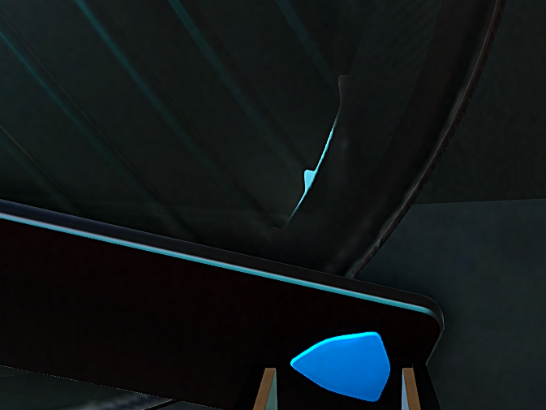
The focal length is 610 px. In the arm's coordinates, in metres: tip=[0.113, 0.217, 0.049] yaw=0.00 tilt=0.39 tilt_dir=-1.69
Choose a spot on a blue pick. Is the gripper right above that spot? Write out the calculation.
Blue pick: pixel (358, 374)
Where the gripper would land: (341, 369)
Error right in the picture ≈ 0.005 m
Error up in the picture ≈ -0.002 m
Picture right, in the arm's axes = (cos(yaw), sin(yaw)) = (cos(0.00), sin(0.00)) = (1.000, 0.000)
Picture up, in the arm's axes = (-sin(yaw), cos(yaw)) = (0.000, 1.000)
Move = error right × picture right + error up × picture up = 0.005 × (1.000, 0.000) + (-0.002) × (0.000, 1.000) = (0.005, -0.002) m
Target = tip + move = (0.113, 0.217) + (0.005, -0.002) = (0.118, 0.215) m
Length of the move = √(0.005² + (-0.002)²) = 0.005 m
Lined up (within 0.02 m)? 0.005 < 0.02, so yes
